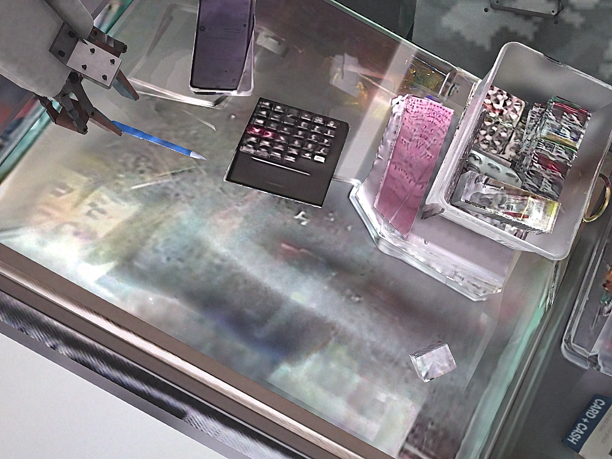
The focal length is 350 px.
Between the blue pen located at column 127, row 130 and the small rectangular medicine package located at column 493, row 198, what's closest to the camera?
small rectangular medicine package
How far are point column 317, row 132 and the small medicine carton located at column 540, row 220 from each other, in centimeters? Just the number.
29.5
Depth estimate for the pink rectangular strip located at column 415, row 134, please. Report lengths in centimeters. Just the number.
49.0
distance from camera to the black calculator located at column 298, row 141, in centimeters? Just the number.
48.0
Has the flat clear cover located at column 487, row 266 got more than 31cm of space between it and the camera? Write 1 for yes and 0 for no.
1
